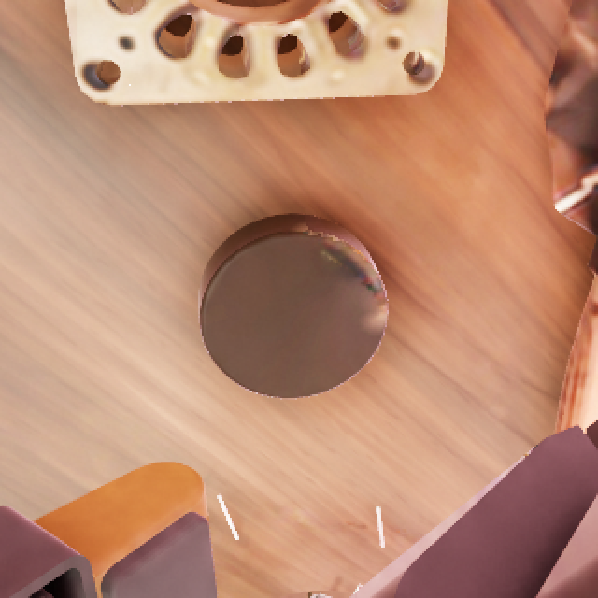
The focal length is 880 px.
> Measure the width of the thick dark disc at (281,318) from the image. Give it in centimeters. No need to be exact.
I'd estimate 5 centimeters.
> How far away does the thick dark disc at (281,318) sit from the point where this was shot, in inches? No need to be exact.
I'd estimate 9 inches.
